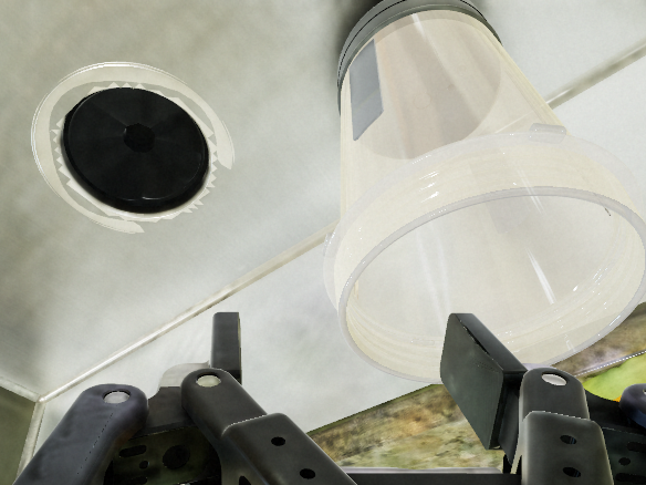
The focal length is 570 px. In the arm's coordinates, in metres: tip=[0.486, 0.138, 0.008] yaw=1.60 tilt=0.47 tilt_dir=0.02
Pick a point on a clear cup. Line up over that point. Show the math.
Clear cup: at (552, 259)
Where the gripper would land: (326, 246)
Offset right in the picture ≈ 0.093 m
Offset up in the picture ≈ -0.020 m
Picture right, in the arm's axes = (cos(yaw), sin(yaw)) = (cos(1.60), sin(1.60)) = (-0.029, 1.000)
Picture up, in the arm's axes = (-sin(yaw), cos(yaw)) = (-1.000, -0.029)
Move = offset right × picture right + offset up × picture up = 0.093 × (-0.029, 1.000) + (-0.020) × (-1.000, -0.029) = (0.017, 0.094) m
Target = tip + move = (0.486, 0.138) + (0.017, 0.094) = (0.503, 0.232) m
Length of the move = √(0.017² + 0.094²) = 0.096 m
Lined up already (within 0.02 m)? 0.096 ≥ 0.02, so no
